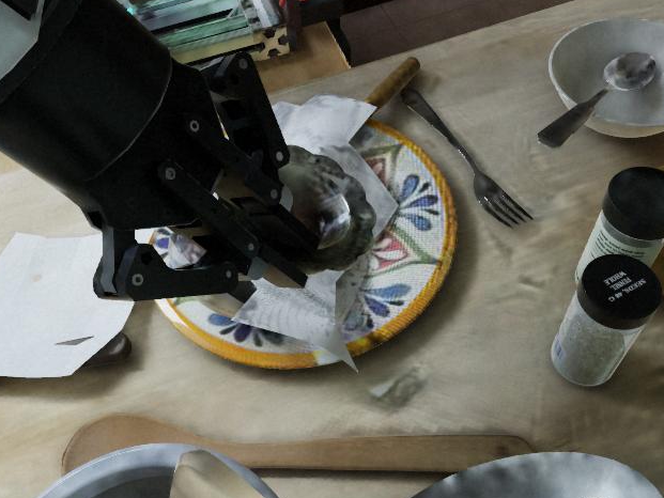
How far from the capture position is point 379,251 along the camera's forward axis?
1.777 ft

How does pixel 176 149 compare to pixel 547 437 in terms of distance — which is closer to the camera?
pixel 176 149

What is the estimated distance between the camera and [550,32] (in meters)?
0.693

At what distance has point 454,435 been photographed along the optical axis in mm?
449

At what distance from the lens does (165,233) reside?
0.557 m

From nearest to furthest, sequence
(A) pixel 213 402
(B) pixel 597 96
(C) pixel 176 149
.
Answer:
(C) pixel 176 149 → (A) pixel 213 402 → (B) pixel 597 96

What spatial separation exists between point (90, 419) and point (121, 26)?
340mm

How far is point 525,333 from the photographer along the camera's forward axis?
498 millimetres

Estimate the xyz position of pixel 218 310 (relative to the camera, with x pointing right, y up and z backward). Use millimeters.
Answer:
(-80, -43, -460)

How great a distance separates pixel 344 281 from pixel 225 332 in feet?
0.341

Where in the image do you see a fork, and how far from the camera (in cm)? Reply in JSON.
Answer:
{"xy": [485, 190], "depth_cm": 57.6}

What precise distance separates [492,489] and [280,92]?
1.722 ft

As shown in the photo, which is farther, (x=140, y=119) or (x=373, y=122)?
(x=373, y=122)

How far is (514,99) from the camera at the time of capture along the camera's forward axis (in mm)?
641

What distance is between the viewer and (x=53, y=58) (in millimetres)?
218

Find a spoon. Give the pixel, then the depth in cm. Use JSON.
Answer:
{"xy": [627, 74], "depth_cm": 61.5}

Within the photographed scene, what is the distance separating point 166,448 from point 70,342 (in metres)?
0.255

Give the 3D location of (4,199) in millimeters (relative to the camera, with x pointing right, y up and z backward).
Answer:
(-311, 47, -618)

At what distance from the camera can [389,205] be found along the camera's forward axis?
558 millimetres
